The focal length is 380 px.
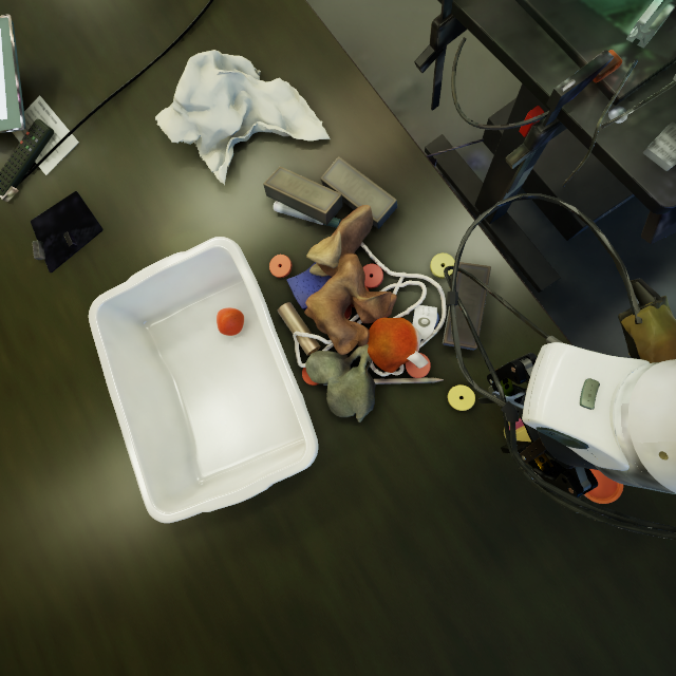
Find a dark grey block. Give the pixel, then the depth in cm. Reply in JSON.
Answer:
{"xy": [318, 195], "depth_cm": 62.0}

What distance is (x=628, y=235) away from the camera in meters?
1.24

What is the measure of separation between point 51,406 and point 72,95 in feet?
2.04

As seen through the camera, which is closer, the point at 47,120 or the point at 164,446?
the point at 164,446

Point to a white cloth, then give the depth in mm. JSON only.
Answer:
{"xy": [216, 121], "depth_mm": 648}

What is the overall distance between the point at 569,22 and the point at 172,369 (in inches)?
30.51

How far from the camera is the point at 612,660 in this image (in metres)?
0.52

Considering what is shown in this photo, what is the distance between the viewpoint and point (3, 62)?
728 mm

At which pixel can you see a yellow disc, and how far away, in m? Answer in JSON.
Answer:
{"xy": [453, 392], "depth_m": 0.581}

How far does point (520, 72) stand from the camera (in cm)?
52.8

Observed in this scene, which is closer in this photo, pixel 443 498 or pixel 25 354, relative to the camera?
pixel 443 498

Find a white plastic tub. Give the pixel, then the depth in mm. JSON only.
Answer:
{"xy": [249, 427], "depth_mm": 638}

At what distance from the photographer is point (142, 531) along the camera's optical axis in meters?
0.66

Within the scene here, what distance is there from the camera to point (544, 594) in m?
0.54

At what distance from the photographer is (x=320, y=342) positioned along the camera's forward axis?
2.084 ft

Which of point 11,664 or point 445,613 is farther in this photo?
point 11,664

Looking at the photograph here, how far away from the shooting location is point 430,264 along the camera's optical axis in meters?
0.61

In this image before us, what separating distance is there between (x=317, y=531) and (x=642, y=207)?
1.40 metres

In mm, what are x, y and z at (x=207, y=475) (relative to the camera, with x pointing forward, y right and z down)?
(642, -218, 230)

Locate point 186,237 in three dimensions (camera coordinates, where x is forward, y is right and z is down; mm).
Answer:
(699, -276, -184)

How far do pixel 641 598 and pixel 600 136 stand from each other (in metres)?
0.62
